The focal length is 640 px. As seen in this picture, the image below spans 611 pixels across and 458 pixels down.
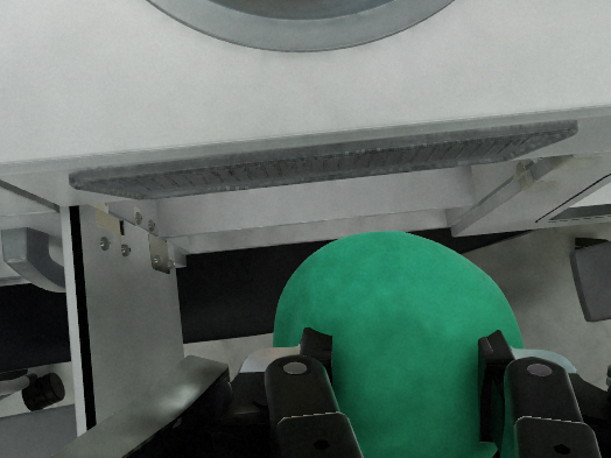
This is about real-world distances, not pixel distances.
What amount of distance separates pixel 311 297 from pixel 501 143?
0.141 meters

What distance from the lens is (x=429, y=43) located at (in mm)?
215

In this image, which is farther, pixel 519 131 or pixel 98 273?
pixel 98 273

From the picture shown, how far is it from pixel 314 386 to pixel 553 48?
0.154 m

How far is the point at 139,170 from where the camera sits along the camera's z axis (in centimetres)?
24.1

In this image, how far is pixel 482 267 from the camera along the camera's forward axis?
1101 millimetres

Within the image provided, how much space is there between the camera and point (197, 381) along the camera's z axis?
11.7cm

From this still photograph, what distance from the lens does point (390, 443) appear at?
138 mm

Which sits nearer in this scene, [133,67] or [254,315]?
[133,67]

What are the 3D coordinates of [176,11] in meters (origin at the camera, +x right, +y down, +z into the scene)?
(-0.043, -0.073, 0.217)

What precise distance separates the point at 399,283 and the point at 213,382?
0.047m

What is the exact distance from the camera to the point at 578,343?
1082mm

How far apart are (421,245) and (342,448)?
7.2 cm

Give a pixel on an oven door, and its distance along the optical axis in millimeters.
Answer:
(578, 198), 433 millimeters

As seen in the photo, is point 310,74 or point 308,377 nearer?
point 308,377

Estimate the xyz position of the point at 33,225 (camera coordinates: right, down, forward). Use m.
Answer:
(-0.138, -0.002, 0.332)

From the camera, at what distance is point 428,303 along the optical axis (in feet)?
0.453

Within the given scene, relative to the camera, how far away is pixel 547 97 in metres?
0.211
